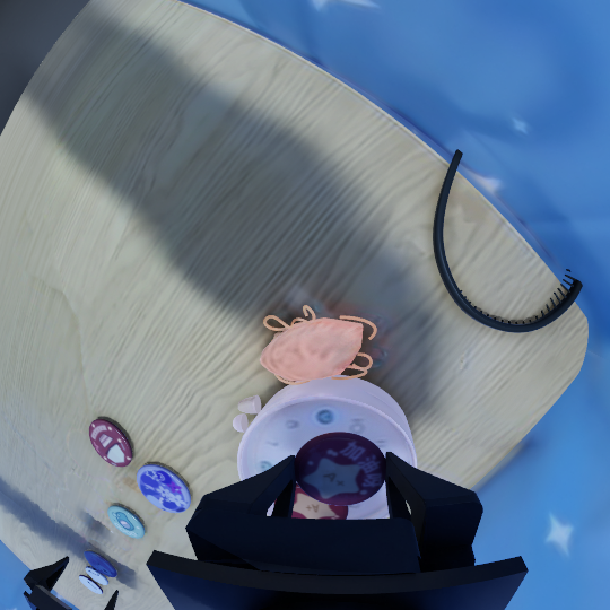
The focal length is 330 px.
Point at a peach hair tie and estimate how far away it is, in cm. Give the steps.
Pixel: (296, 341)
Edge pixels: (263, 349), (362, 338)
Apparent size = sqrt((362 - 263)^2 + (349 - 338)^2) = 100 px
Physical size ≈ 6.2 cm
Distance = focal length * physical size / apparent size = 330 * 6.2 / 100 = 20.5 cm
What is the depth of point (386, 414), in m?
0.192
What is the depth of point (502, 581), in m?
0.062
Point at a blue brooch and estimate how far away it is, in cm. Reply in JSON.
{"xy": [125, 519], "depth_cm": 26.0}
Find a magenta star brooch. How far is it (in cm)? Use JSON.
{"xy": [341, 471], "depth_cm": 16.1}
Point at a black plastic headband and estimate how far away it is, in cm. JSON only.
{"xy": [463, 306], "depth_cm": 20.5}
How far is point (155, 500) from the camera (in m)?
0.251
